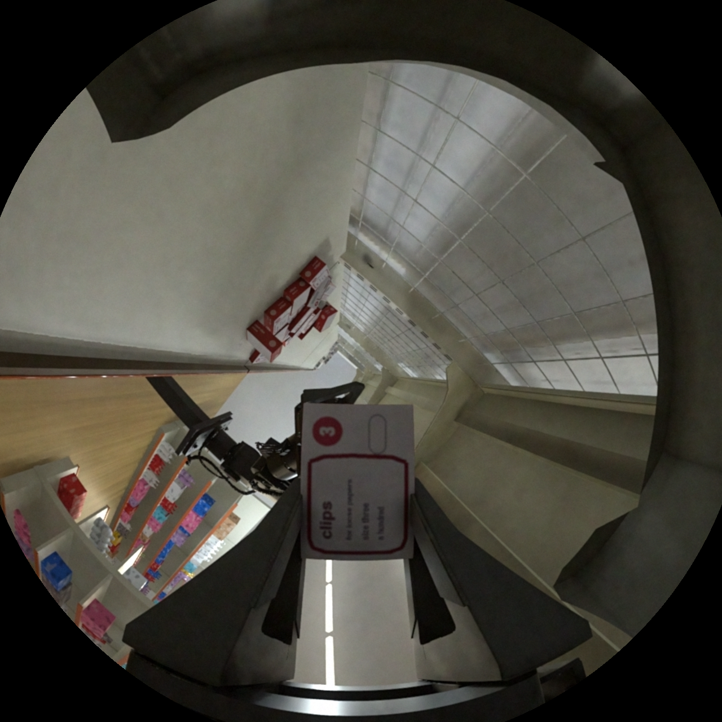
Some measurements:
Question: The paper clip box at pixel <264, 338> and the spot at <491, 252>: which one is nearer to the camera? Tell me briefly.
Answer: The spot at <491, 252>, I think.

Question: Estimate the true distance between the spot at <502, 489> and the paper clip box at pixel <264, 338>. Use cm. Tell me briefly.
Answer: Straight line: 38.2 cm.

Question: The spot at <189, 130> — depth? Use cm. Tell me briefly.
Answer: About 7.7 cm.

Question: What depth does the camera see the spot at <464, 224> at? Use cm. Tell me briefly.
Answer: That's 29.0 cm.

Question: depth from camera for the spot at <334, 178>
Use cm. Tell me briefly.
Answer: Estimated at 23.5 cm.

Question: From this vantage point, how far off is the spot at <383, 226>? Use cm. Tell me briefly.
Answer: 42.6 cm from the camera.

Question: How far does the spot at <351, 77> lie from the point of view of this shot? Use cm. Tell me briefly.
Answer: It's roughly 11.6 cm from the lens.

